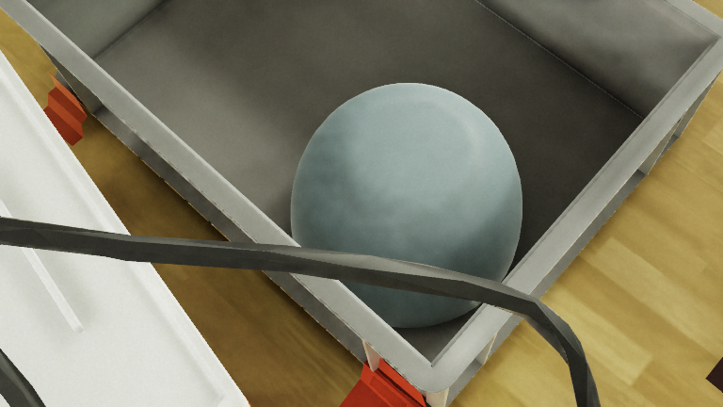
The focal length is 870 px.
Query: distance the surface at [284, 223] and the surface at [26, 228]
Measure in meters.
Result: 0.468
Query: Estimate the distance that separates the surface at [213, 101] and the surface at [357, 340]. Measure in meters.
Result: 0.217
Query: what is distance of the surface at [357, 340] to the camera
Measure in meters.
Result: 0.570
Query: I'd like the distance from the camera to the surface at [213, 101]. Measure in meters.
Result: 0.657
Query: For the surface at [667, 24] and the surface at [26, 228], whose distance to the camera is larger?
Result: surface at [667, 24]
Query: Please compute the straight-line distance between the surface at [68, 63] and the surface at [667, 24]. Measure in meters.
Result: 0.373
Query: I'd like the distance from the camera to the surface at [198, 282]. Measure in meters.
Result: 0.599
